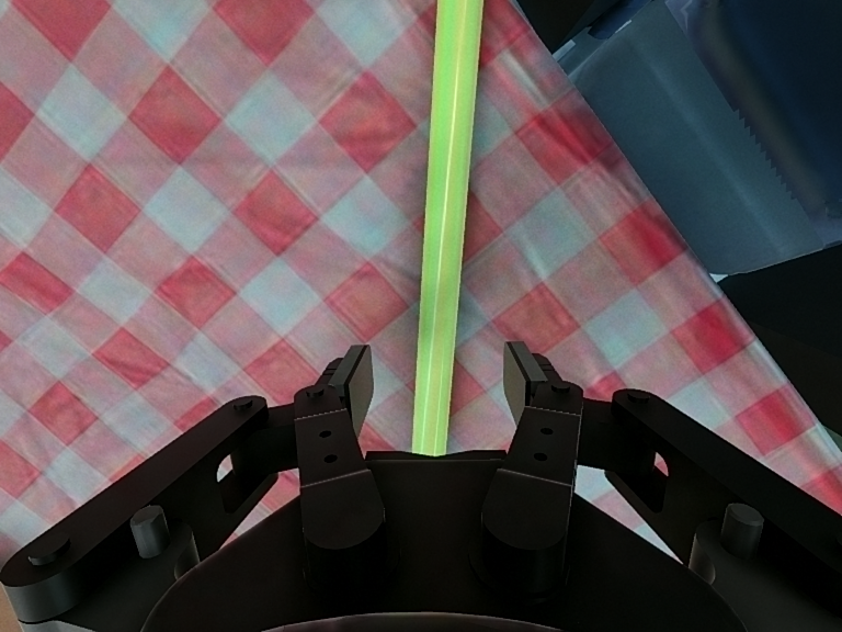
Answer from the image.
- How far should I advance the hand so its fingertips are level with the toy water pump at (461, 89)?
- Roughly 3cm.
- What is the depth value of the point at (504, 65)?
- That's 17cm.
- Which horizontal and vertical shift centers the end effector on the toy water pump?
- Just 1cm to the right and 10cm up.
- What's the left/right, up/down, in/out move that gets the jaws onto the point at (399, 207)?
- 2cm to the left, 6cm up and 5cm forward in the hand's frame.
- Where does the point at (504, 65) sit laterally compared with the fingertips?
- 3cm to the right.
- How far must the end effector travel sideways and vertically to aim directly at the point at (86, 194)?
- Correction is 17cm to the left and 6cm up.
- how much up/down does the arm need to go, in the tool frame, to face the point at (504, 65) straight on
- About 12cm up.
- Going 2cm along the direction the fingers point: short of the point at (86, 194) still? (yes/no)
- yes
